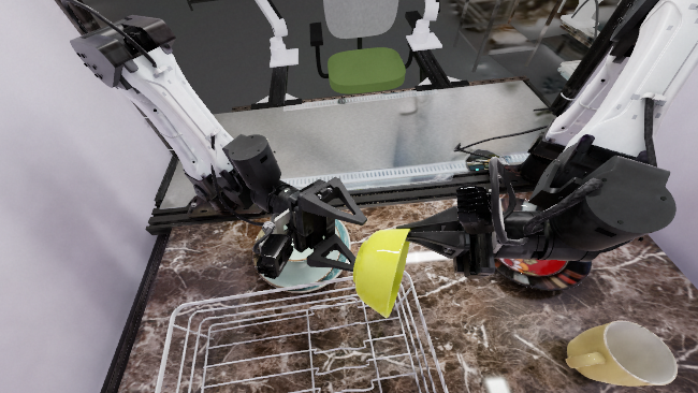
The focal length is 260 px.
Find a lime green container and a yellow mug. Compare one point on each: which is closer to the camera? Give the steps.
Lime green container: at (389, 262), depth ≈ 27.9 cm
Yellow mug: at (620, 345), depth ≈ 41.3 cm
Depths: 27.9 < 41.3
Closer to the camera: lime green container
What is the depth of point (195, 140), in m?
0.390
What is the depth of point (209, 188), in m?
0.555
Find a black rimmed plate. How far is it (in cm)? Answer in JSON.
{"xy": [562, 281], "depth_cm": 49.5}
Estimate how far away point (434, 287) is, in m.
0.532
